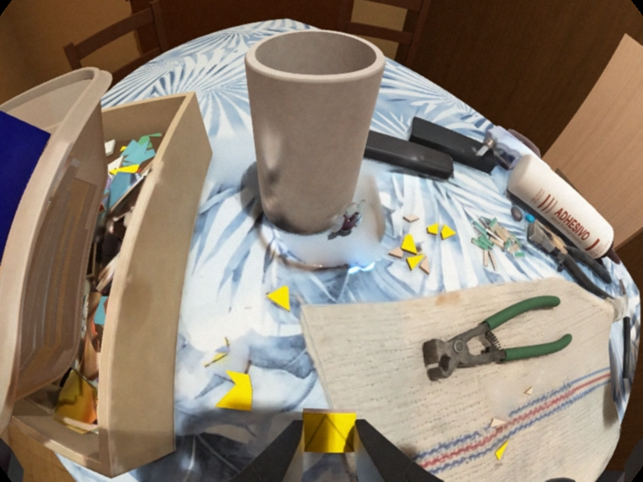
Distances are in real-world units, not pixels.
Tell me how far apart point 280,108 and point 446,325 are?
209 mm

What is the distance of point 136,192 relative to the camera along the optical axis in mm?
188

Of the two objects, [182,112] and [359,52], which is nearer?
[359,52]

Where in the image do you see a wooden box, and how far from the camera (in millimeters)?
[131, 436], 97 millimeters

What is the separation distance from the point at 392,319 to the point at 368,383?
5.6cm

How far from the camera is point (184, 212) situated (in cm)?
21.3

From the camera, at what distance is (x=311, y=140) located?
5.91 inches

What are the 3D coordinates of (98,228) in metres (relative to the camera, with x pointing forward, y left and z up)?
(0.186, 0.202, 0.011)

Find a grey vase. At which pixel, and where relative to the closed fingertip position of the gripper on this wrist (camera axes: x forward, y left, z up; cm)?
[331,83], offset (3.1, -0.4, 15.2)

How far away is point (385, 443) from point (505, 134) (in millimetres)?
408

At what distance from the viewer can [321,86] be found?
0.392 ft

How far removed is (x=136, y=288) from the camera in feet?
0.446

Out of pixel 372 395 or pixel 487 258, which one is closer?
pixel 372 395

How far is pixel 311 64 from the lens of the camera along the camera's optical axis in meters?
0.181

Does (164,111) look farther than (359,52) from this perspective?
Yes

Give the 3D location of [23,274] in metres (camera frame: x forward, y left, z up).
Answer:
(0.061, 0.121, -0.014)

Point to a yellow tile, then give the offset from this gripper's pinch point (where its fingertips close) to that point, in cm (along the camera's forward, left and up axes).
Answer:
(325,429), offset (-0.3, 0.0, 0.3)

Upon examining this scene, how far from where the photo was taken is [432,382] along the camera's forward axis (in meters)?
0.185

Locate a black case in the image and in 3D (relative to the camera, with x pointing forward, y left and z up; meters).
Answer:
[411, 151], at (0.290, -0.104, 0.104)

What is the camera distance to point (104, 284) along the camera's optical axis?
0.495ft

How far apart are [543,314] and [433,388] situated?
0.533 ft
